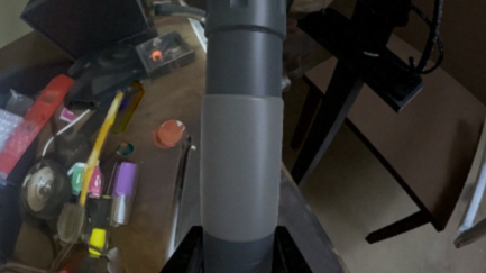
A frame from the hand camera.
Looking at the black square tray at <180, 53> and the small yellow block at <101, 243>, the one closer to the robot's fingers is the small yellow block.
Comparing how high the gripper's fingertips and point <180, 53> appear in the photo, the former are lower.
